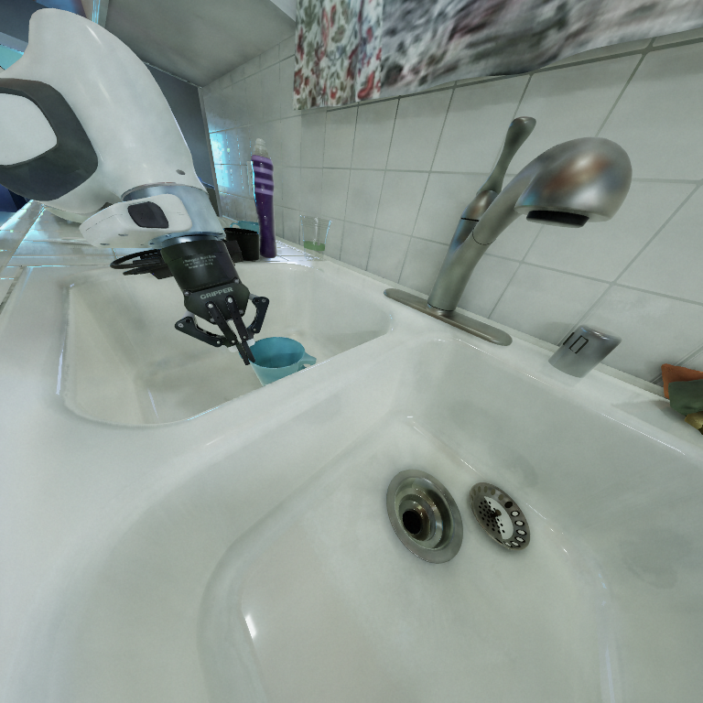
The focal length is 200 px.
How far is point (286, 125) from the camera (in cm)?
61.2
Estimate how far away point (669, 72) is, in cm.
21.7
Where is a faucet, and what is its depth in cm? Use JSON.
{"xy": [513, 136], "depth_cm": 22.4}
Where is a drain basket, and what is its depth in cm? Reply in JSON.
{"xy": [510, 506], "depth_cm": 32.5}
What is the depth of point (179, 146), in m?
0.225
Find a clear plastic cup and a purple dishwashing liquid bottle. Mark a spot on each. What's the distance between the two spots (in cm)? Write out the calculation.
Clear plastic cup: at (316, 239), depth ≈ 57.6 cm
Purple dishwashing liquid bottle: at (263, 182), depth ≈ 46.7 cm
Difference in the image plane ≈ 12.5 cm
Depth difference = 57.6 − 46.7 = 10.9 cm
Straight-line distance = √(difference in the image plane² + depth difference²) = √(12.5² + 10.9²) = 16.6 cm
